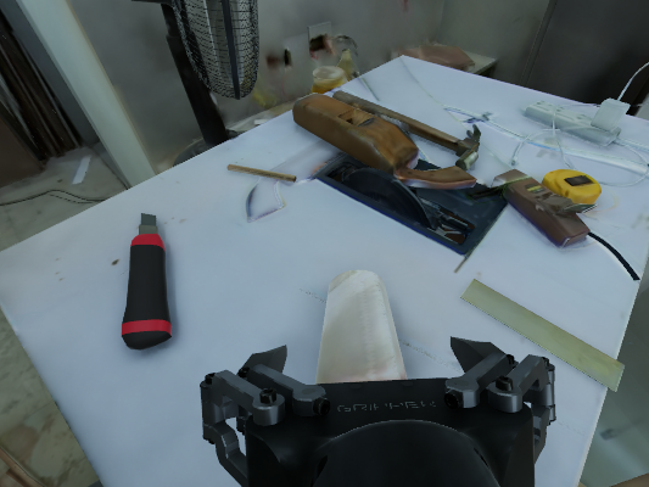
In this image, the white power strip near [544, 113] is behind the surface at [550, 485] by roughly 33.7 cm.
In this image, the brown wooden hand plane near [319, 119] is behind the surface at [481, 479] by roughly 48.5 cm.
In this image, the surface at [429, 225] is behind the surface at [378, 431] by roughly 35.6 cm.
The brown wooden hand plane near [319, 119] and the white power strip near [544, 113] are 40.3 cm apart.
Measured from the camera, the small brown block plane near [566, 225] is 38.2 cm away.
Depth comparison of the surface at [214, 162] and the surface at [603, 460]: the farther is the surface at [603, 460].
The image puts the surface at [154, 241] at a depth of 40.9 cm.
The surface at [378, 431] and the small brown block plane near [566, 225] are 41.6 cm apart.
